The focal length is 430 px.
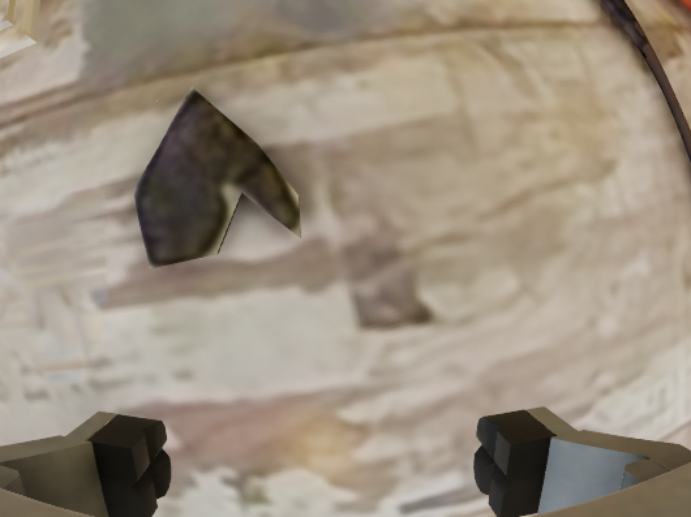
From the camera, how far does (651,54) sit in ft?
0.409

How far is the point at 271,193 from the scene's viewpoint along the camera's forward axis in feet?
0.389

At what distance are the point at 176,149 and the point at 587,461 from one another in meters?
0.126

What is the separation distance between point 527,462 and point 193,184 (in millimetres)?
109

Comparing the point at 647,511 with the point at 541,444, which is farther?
the point at 541,444

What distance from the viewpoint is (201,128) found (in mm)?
116

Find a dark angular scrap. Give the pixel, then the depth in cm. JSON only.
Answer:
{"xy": [204, 207], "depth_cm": 11.8}

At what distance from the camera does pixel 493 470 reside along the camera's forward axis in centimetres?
7.8

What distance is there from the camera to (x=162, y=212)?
0.117 meters

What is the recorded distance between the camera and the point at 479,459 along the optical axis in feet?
0.274

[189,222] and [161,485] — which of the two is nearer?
[161,485]

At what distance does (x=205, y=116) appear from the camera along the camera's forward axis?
117mm

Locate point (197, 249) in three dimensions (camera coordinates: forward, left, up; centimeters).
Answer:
(11.9, 4.3, 0.2)

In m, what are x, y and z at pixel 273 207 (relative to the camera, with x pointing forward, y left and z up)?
(0.119, 0.020, 0.014)

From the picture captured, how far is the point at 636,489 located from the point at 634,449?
0.083ft

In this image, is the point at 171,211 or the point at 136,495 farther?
the point at 171,211

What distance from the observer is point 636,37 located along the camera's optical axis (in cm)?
12.4

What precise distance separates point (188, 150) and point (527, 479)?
0.387 feet
